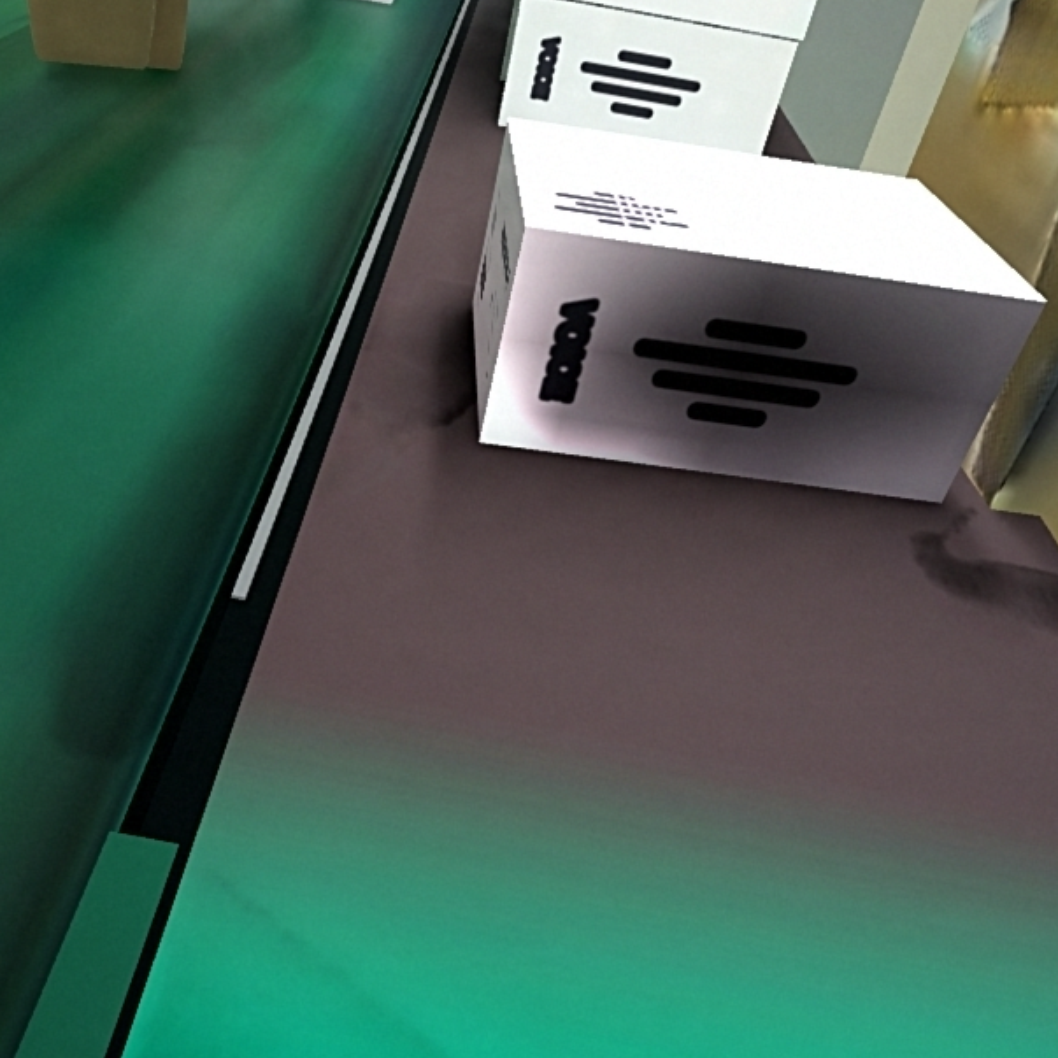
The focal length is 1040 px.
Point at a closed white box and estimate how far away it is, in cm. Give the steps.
Pixel: (925, 334)
Opposite edges: (477, 277), (1017, 359)
Apparent size = sqrt((1017 - 477)^2 + (359 - 277)^2) = 546 px
Real size: about 24.4 cm
Distance = focal length * real size / apparent size = 1040 * 24.4 / 546 = 46.5 cm
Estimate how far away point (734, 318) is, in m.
0.45
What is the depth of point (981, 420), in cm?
47.3
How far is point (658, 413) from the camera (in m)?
0.47
